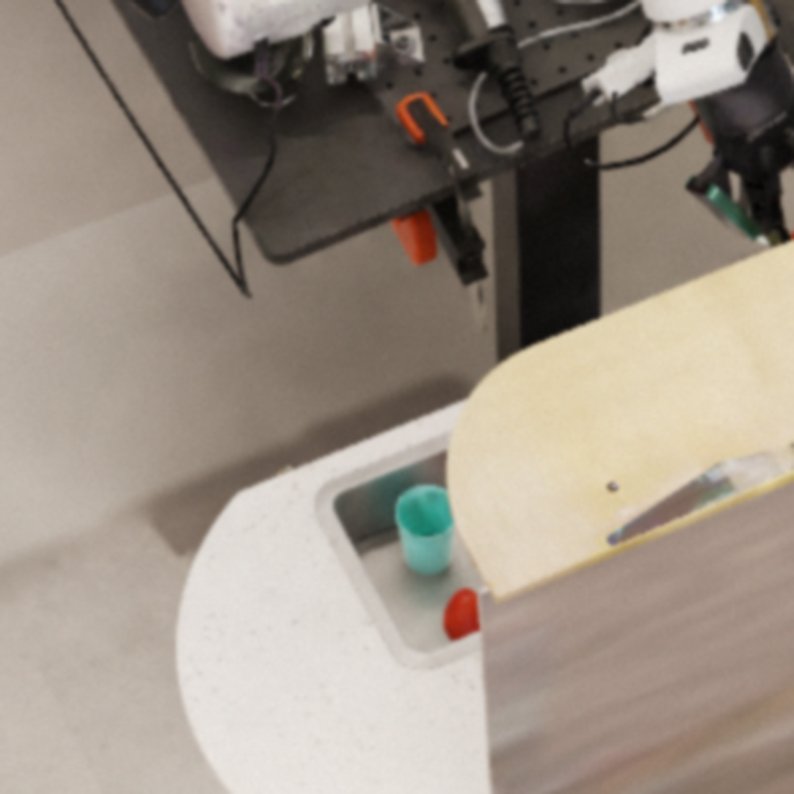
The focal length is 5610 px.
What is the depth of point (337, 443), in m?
5.052
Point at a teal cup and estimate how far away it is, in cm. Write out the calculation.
Pixel: (426, 527)
Opposite edges: (417, 486), (436, 571)
Size in pixels = sqrt((436 - 417)**2 + (571 - 486)**2) = 87 px
True size ~ 7.0 cm
Depth = focal length * true size / size in pixels = 5610 * 7.0 / 87 = 451.4 cm
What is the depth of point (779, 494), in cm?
389.4
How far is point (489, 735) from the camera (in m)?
3.981
